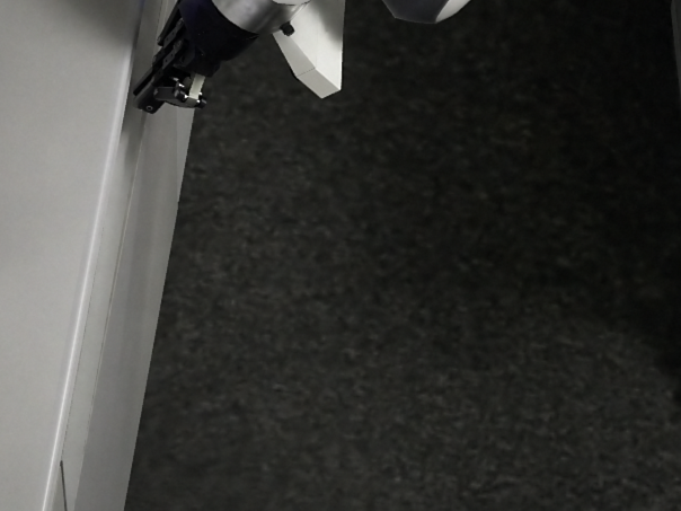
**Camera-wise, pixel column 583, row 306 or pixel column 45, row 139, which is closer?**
pixel column 45, row 139

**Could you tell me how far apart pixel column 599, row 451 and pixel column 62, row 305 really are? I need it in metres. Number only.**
1.1

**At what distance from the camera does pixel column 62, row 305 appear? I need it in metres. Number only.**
3.3

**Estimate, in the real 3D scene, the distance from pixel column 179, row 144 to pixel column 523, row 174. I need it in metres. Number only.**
0.5

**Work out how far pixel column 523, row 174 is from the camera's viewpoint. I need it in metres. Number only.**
4.4

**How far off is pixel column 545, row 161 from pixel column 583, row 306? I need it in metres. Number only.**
0.2

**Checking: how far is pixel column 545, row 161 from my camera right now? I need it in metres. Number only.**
4.4

